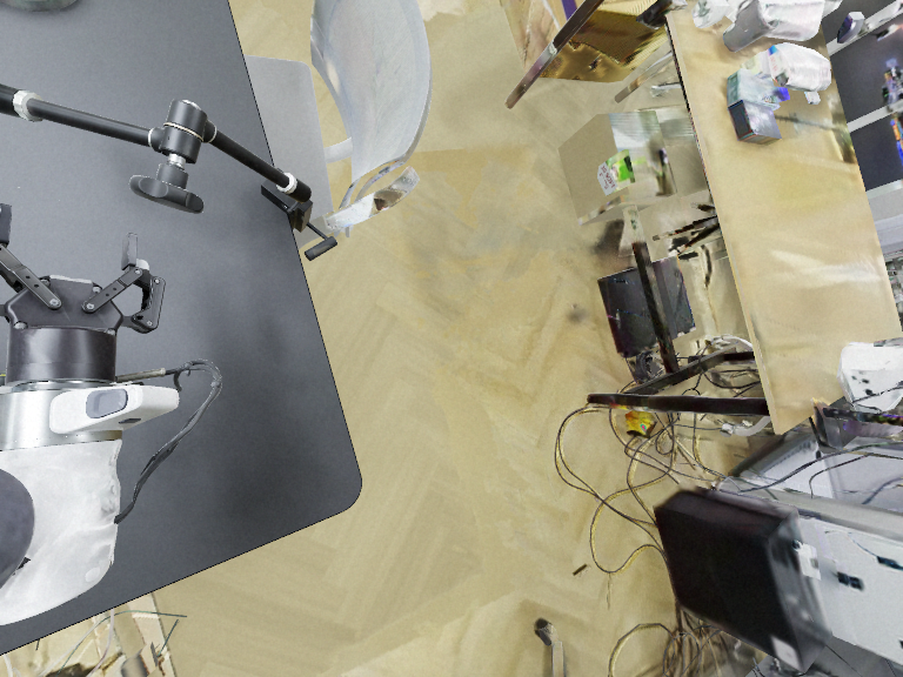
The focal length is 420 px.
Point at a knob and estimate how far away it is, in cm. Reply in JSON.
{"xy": [169, 173], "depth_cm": 47.0}
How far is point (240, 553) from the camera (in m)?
0.652
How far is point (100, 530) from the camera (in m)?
0.361
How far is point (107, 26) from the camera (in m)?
0.658
